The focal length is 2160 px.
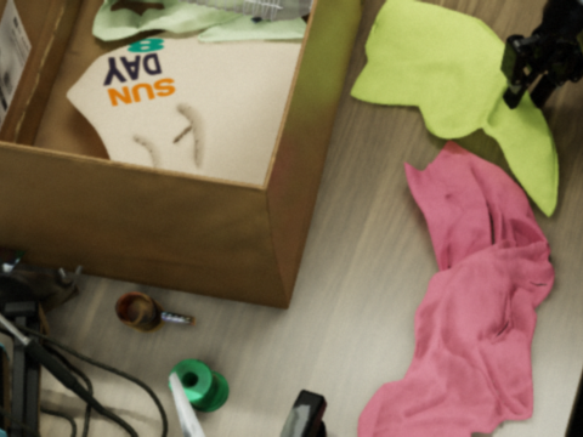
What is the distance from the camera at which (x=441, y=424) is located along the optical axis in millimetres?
2340

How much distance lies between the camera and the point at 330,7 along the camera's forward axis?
241.2 cm

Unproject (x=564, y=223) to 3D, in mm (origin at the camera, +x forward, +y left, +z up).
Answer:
(2463, -311, -6)

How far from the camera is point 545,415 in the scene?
2344mm

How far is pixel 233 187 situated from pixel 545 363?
42.0 centimetres

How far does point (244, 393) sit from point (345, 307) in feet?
0.501

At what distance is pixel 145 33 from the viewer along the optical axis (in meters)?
2.633

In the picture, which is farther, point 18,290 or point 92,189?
point 18,290

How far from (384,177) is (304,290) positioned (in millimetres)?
173

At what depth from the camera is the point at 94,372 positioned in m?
2.418

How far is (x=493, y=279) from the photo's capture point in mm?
2395

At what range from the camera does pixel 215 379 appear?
2377mm

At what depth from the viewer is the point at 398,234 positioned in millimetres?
2474

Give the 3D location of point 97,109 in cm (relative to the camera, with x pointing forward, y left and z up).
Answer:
(251.3, 22.5, 12.6)

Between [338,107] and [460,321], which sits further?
[338,107]

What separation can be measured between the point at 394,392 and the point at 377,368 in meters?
0.045
